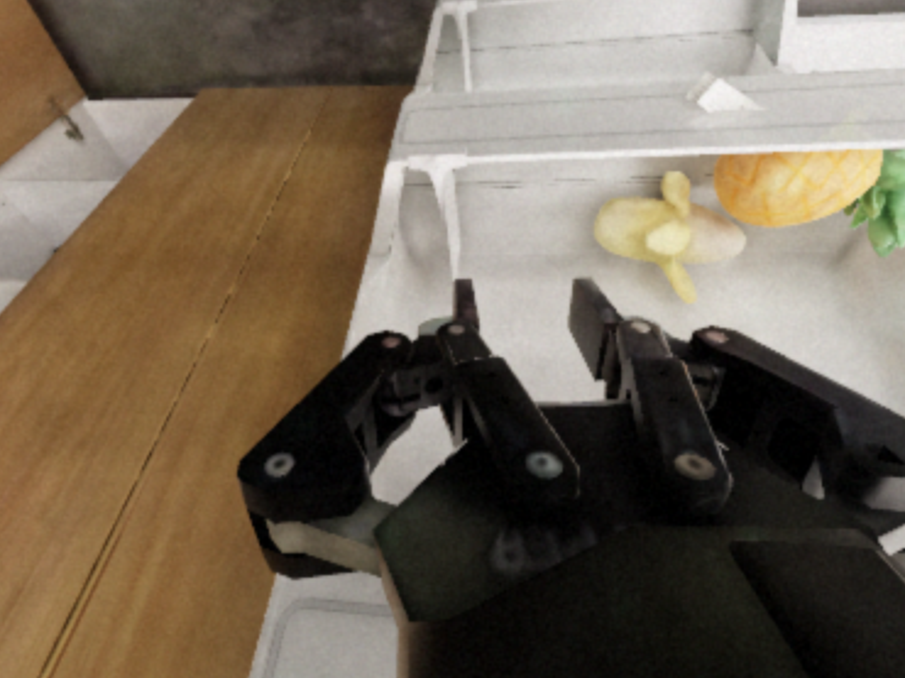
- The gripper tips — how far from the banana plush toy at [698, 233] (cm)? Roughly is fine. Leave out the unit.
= 29
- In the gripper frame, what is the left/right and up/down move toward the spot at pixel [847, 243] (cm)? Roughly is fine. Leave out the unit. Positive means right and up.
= 35, -6
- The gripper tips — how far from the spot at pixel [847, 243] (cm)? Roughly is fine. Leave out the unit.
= 44
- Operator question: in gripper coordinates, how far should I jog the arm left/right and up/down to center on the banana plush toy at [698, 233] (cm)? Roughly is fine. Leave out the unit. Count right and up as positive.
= 19, -4
